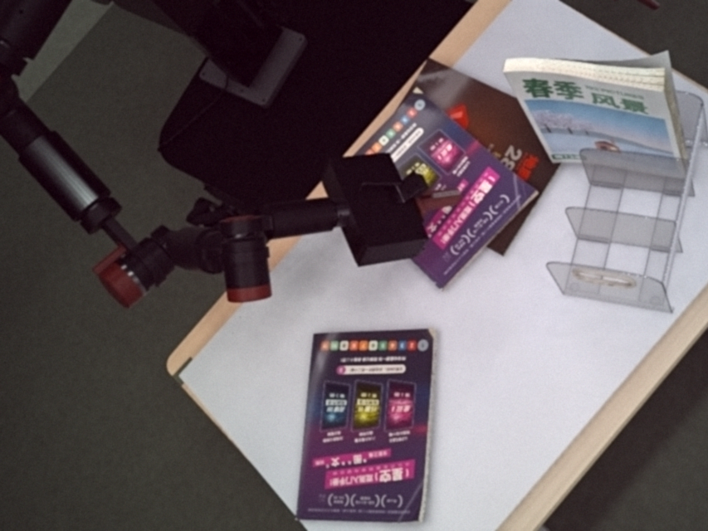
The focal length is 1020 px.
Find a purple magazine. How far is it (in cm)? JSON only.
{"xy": [349, 388], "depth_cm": 138.2}
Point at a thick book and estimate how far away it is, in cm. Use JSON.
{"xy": [565, 108], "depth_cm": 122.0}
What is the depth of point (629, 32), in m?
2.19
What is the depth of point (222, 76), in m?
2.12
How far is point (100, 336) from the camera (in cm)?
240.7
